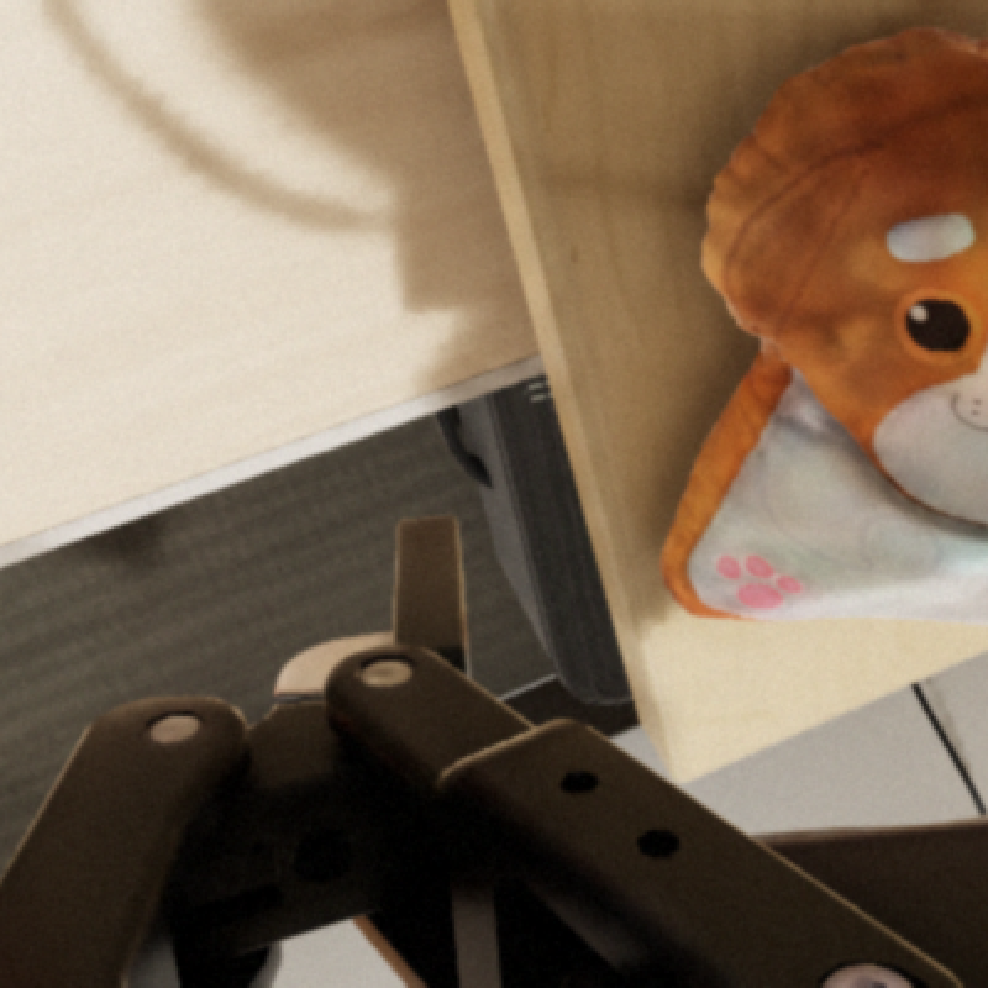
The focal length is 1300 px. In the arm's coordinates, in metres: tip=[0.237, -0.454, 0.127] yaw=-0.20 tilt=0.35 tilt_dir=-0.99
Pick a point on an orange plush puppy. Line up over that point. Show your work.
Orange plush puppy: pixel (850, 475)
Going straight down, the gripper lands at: (419, 141)
Offset right in the picture ≈ 0.048 m
Offset up in the picture ≈ -0.030 m
Picture right, in the arm's axes = (cos(yaw), sin(yaw)) = (cos(-0.20), sin(-0.20)) = (0.980, -0.199)
Picture up, in the arm's axes = (-sin(yaw), cos(yaw)) = (0.199, 0.980)
Move = offset right × picture right + offset up × picture up = 0.048 × (0.980, -0.199) + (-0.030) × (0.199, 0.980) = (0.041, -0.039) m
New position = tip + move = (0.237, -0.454) + (0.041, -0.039) = (0.278, -0.493) m
Length of the move = √(0.041² + (-0.039)²) = 0.057 m
Lined up before moving (within 0.02 m)? 0.057 ≥ 0.02, so no
